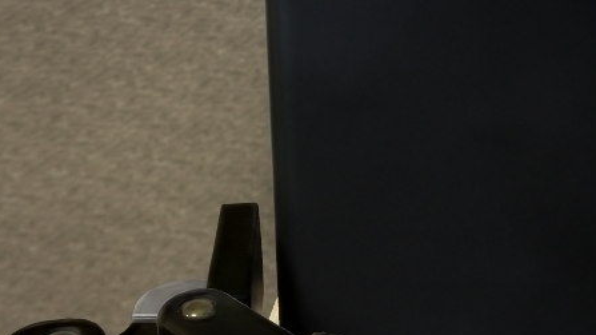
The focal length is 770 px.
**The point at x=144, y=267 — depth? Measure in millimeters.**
Approximately 935 mm.

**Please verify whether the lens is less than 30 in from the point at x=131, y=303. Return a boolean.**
false

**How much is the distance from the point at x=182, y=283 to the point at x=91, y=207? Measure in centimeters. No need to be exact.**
Roughly 84 cm in a straight line.

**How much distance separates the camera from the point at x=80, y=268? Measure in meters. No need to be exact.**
The camera is 0.93 m from the point at x=80, y=268.

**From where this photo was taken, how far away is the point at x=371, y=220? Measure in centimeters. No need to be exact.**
It's about 16 cm away.

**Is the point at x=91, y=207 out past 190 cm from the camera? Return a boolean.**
false

